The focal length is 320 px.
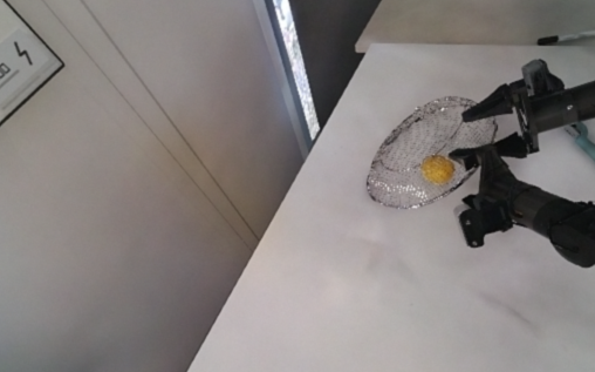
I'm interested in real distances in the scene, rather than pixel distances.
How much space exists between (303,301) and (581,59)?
846 millimetres

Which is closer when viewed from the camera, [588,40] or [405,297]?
[405,297]

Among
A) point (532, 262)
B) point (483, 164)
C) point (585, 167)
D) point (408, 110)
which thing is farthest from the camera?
point (408, 110)

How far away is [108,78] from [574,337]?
1.038 metres

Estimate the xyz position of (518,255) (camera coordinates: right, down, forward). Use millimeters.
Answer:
(385, 127, 604)

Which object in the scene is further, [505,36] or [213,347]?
[505,36]

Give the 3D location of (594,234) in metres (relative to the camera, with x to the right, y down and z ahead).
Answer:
(0.335, 0.058, 0.400)

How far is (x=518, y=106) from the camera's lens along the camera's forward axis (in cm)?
57.8

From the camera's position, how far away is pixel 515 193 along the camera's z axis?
0.507 meters

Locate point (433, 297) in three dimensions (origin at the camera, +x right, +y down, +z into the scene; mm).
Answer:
(239, 203, 591)

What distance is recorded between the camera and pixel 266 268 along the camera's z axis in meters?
0.695

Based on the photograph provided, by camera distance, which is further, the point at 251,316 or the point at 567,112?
the point at 251,316

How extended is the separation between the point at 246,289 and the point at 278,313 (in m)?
0.091

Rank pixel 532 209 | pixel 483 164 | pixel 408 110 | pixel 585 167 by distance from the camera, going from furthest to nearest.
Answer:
pixel 408 110 → pixel 585 167 → pixel 483 164 → pixel 532 209

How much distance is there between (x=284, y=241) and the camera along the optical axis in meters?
0.725

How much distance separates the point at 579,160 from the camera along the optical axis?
68.6cm

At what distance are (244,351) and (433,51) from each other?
3.043 ft

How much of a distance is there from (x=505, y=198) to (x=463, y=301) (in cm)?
19.2

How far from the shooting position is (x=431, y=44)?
1.015m

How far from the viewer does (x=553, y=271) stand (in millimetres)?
577

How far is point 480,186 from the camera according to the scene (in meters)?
0.551

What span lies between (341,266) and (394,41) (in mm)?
761

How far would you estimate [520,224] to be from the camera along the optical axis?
50.0 cm
